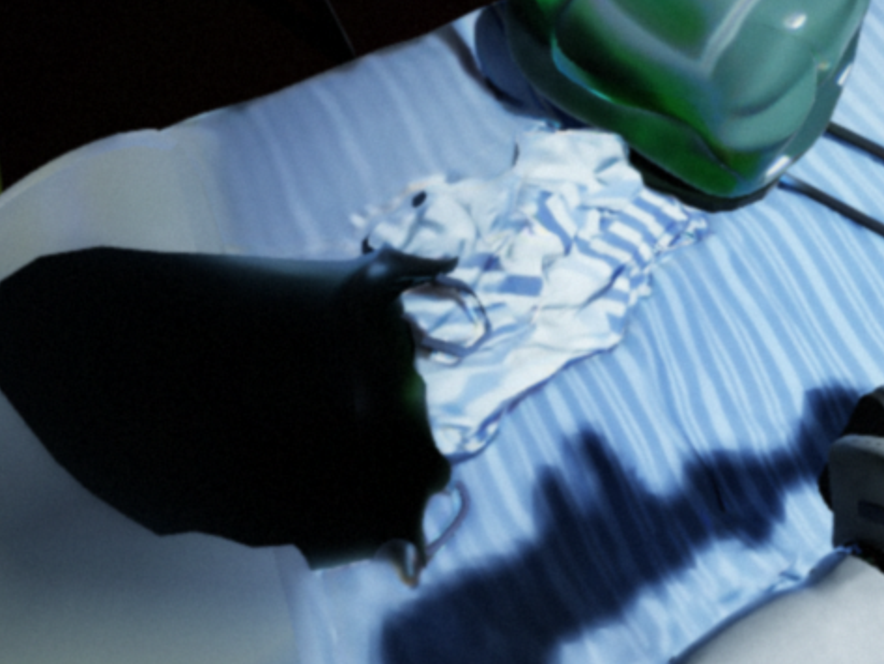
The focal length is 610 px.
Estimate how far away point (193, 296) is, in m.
0.668
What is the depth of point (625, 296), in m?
0.763
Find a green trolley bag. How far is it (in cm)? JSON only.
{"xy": [746, 28], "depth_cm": 65.4}
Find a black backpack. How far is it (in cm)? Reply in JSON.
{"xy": [232, 382], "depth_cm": 62.2}
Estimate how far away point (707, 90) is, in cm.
66.6
